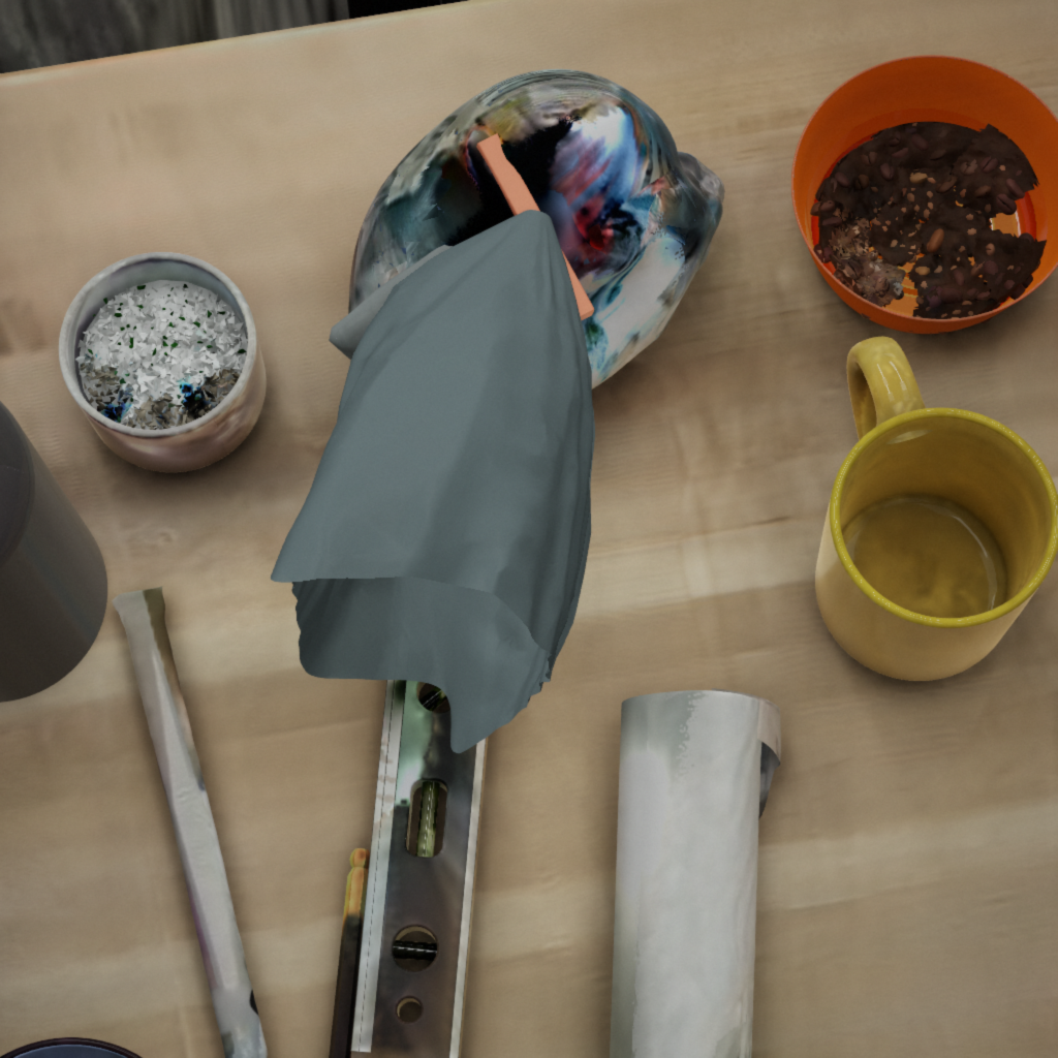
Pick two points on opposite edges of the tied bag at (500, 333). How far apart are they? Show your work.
Actual size ≈ 25.3 cm
Edges: (374, 679), (595, 74)
Size in pixels = √((595 − 374)² + (679 − 74)²) = 644 px
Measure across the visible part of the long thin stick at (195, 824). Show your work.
Actual size ≈ 1.6 cm
Edges: (173, 830), (213, 821)
Size in pixels = √((213 − 173)² + (830 − 821)²) = 41 px
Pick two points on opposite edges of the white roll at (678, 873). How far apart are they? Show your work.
Actual size ≈ 5.5 cm
Edges: (615, 871), (757, 876)
Size in pixels = √((757 − 615)² + (876 − 871)²) = 142 px
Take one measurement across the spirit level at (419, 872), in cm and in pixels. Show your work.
Actual size ≈ 4.3 cm
Edges: (369, 867), (476, 878)
Size in pixels = √((476 − 369)² + (878 − 867)²) = 108 px
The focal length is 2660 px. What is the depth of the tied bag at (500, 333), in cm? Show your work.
Depth = focal length × actual size ÷ size in pixels = 2660 × 25.3 ÷ 644 = 104.5 cm
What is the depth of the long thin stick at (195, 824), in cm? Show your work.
Depth = focal length × actual size ÷ size in pixels = 2660 × 1.6 ÷ 41 = 103.8 cm
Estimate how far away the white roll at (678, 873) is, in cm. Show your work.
Depth = focal length × actual size ÷ size in pixels = 2660 × 5.5 ÷ 142 = 103.0 cm
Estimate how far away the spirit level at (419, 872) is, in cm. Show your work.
Depth = focal length × actual size ÷ size in pixels = 2660 × 4.3 ÷ 108 = 105.9 cm
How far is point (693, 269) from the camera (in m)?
1.07
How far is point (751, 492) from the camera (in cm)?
111.1
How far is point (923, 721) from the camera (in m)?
1.08
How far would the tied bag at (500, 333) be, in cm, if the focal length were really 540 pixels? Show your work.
Depth = focal length × actual size ÷ size in pixels = 540 × 25.3 ÷ 644 = 21.2 cm
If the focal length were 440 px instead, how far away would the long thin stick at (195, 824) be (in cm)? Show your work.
Depth = focal length × actual size ÷ size in pixels = 440 × 1.6 ÷ 41 = 17.2 cm
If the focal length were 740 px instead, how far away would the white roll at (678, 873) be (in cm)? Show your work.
Depth = focal length × actual size ÷ size in pixels = 740 × 5.5 ÷ 142 = 28.7 cm
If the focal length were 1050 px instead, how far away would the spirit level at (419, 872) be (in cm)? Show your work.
Depth = focal length × actual size ÷ size in pixels = 1050 × 4.3 ÷ 108 = 41.8 cm
